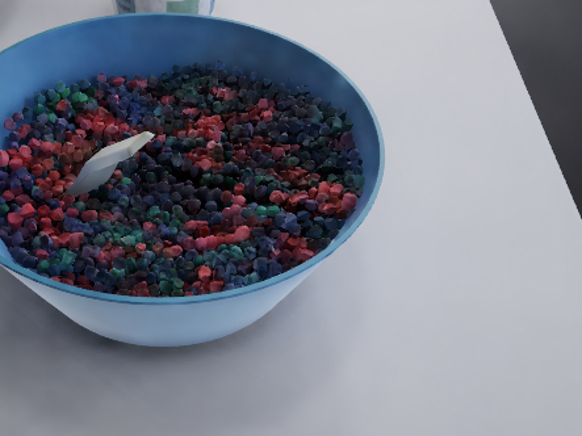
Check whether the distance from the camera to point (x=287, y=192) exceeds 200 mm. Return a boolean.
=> True
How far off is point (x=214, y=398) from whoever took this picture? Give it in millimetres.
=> 292
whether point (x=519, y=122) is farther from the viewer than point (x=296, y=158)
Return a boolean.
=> True
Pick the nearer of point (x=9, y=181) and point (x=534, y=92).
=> point (x=9, y=181)
